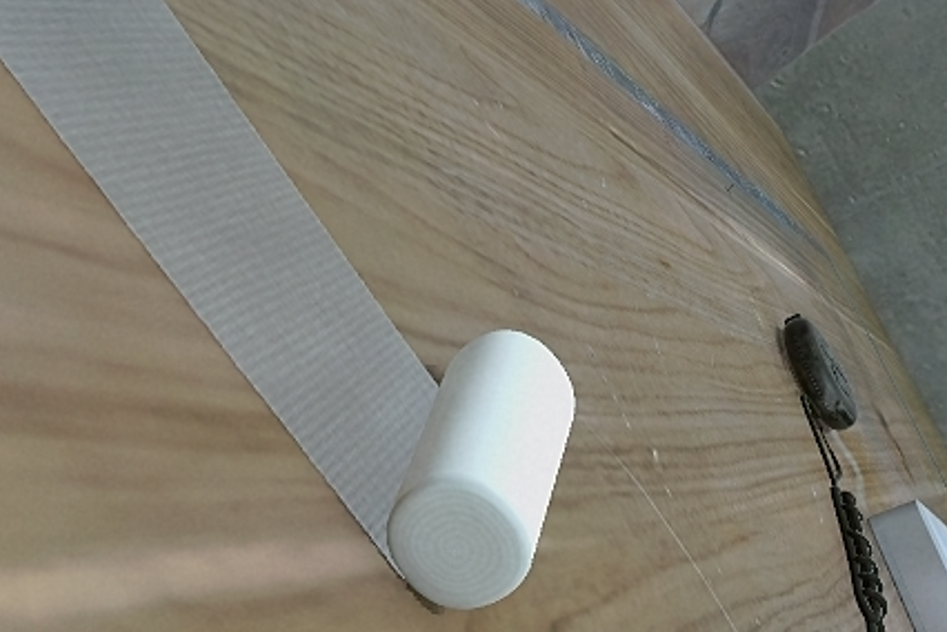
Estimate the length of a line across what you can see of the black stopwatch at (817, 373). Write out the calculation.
Actual size ≈ 7.3 cm
Edge pixels: (789, 316), (845, 429)
Apparent size = √((845 − 789)² + (429 − 316)²) = 126 px
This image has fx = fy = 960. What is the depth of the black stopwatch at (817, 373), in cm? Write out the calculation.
Depth = focal length × actual size / apparent size = 960 × 7.3 / 126 = 55.6 cm
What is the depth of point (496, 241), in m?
0.271
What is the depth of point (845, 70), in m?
1.241
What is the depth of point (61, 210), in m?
0.139
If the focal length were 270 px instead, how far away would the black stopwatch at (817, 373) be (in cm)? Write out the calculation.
Depth = focal length × actual size / apparent size = 270 × 7.3 / 126 = 15.6 cm
